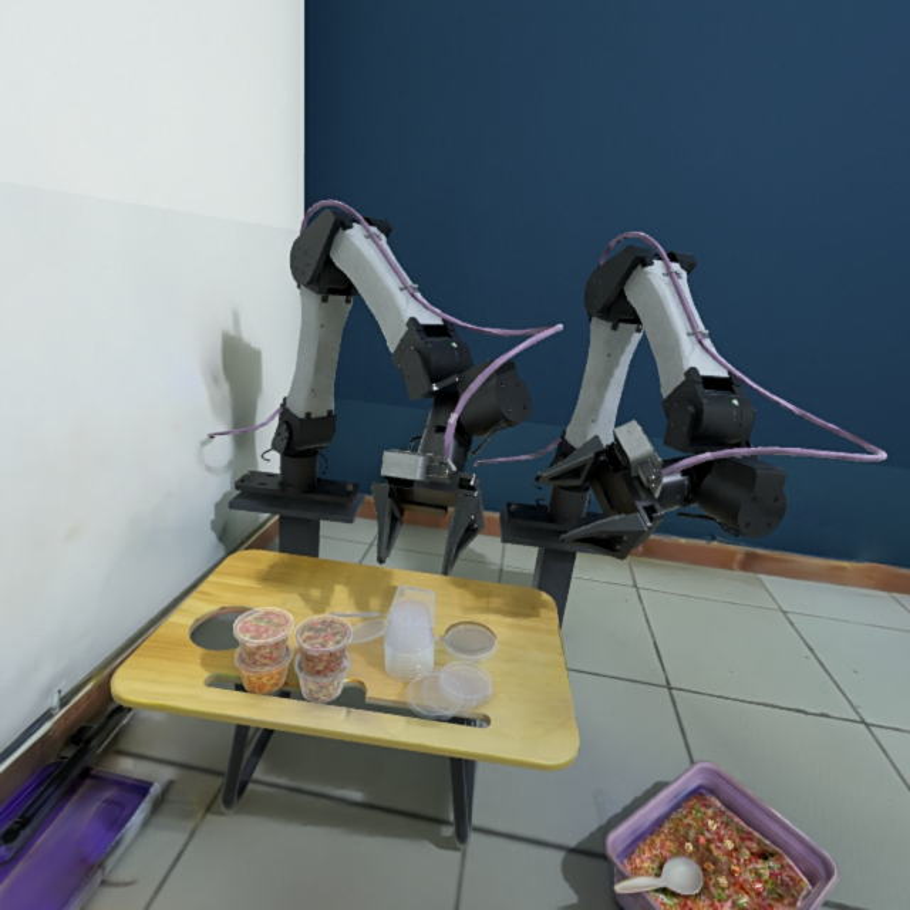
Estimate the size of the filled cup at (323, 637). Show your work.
True span ≈ 5.7 cm
Endpoints: (323, 614), (323, 675)
Span in pixels = 675 - 614 = 61 px
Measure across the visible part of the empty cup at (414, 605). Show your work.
True span ≈ 4.4 cm
Endpoints: (392, 602), (434, 609)
Span in pixels = √((434 - 392)² + (609 - 602)²) = 43 px
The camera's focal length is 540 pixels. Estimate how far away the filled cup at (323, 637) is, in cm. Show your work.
Depth = focal length · true span / span in pixels = 540 · 5.7 / 61 = 50.5 cm
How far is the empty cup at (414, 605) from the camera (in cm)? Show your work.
Depth = focal length · true span / span in pixels = 540 · 4.4 / 43 = 55.3 cm
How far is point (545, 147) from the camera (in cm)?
105.6
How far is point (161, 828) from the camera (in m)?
0.61
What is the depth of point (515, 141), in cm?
105.9
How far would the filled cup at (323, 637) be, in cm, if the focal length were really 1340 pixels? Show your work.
Depth = focal length · true span / span in pixels = 1340 · 5.7 / 61 = 125.2 cm
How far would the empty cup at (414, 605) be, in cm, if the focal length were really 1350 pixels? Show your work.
Depth = focal length · true span / span in pixels = 1350 · 4.4 / 43 = 138.1 cm
